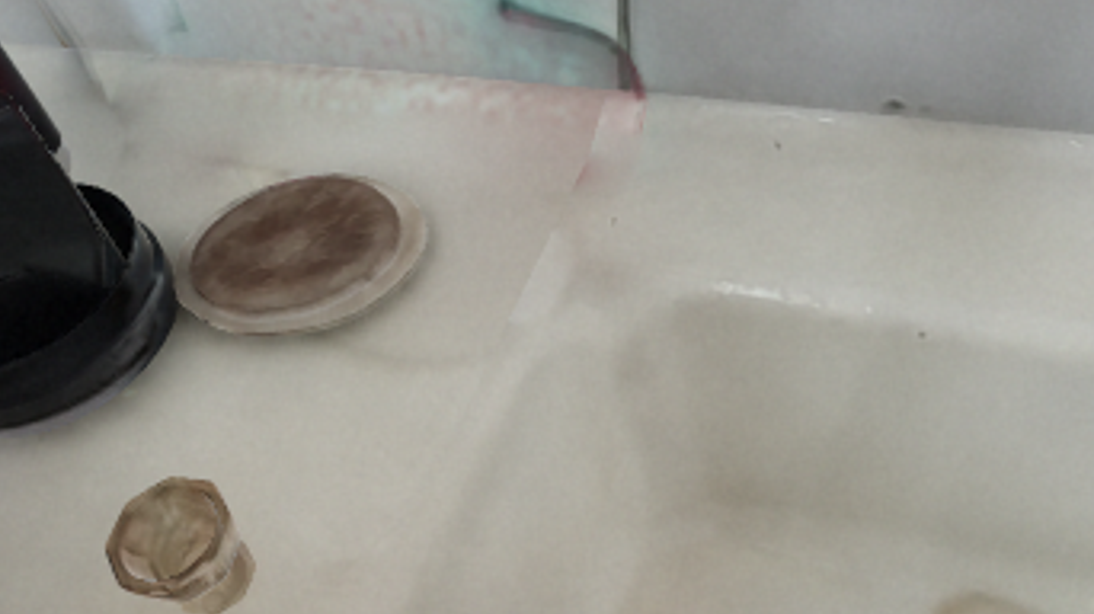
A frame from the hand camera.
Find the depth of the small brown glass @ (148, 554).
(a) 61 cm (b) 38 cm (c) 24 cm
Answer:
c
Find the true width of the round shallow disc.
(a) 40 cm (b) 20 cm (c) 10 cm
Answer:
c
